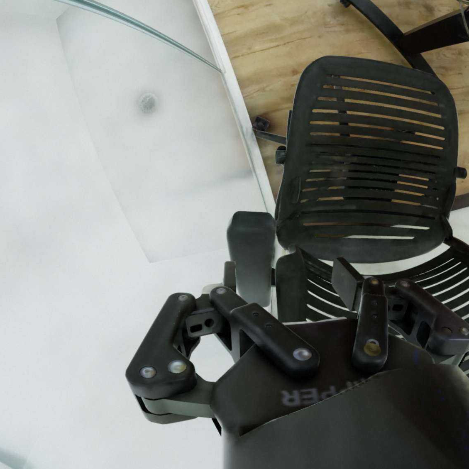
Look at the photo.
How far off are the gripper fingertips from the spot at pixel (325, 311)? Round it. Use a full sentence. From the fingertips, the distance to the spot at pixel (325, 311) comes to 25 cm.
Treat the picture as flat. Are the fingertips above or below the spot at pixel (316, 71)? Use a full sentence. In the picture, the fingertips are below the spot at pixel (316, 71).
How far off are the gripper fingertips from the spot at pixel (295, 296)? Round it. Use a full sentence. From the fingertips, the distance to the spot at pixel (295, 296) comes to 20 cm.
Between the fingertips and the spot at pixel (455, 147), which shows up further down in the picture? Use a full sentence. The fingertips are further down in the picture.
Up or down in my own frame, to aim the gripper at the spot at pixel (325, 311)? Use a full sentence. In the end effector's frame, the vertical direction toward the spot at pixel (325, 311) is down.
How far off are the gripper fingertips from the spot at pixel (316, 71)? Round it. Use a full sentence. From the fingertips, the distance to the spot at pixel (316, 71) comes to 42 cm.
